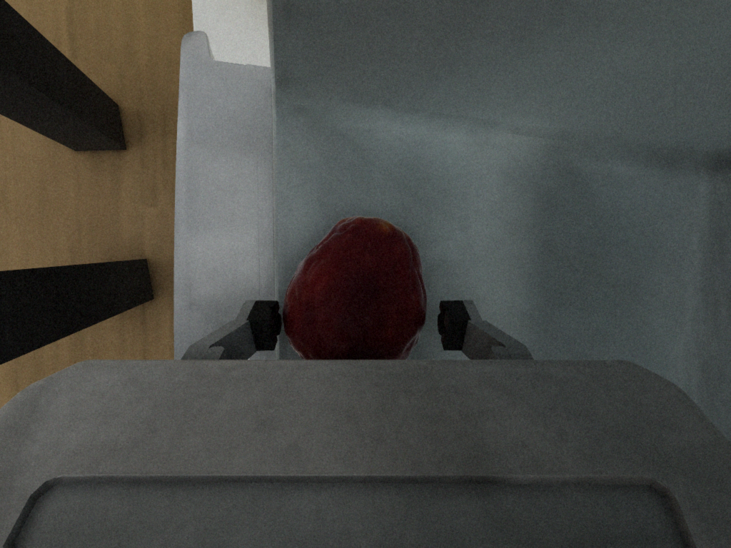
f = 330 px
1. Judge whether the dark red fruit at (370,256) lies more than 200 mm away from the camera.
nope
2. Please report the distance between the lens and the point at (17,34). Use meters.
0.631 m
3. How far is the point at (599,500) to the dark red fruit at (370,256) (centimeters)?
10.1 cm
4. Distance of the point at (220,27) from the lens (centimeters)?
46.5 cm
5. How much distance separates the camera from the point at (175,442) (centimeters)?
8.3 cm
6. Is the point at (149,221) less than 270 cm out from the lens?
yep
